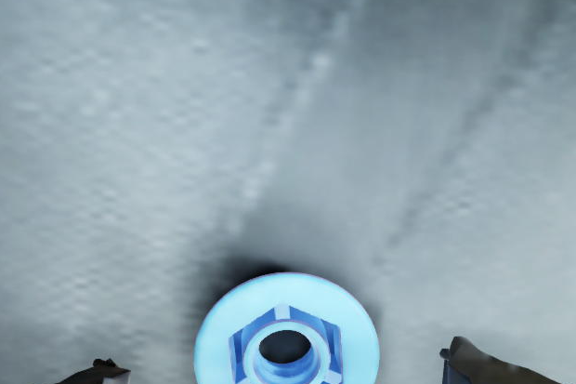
I want to point straight at the spot at (215, 44). In my camera view, up or down? -> up
Looking at the image, is the spot at (215, 44) situated on the gripper's left or right? -> left
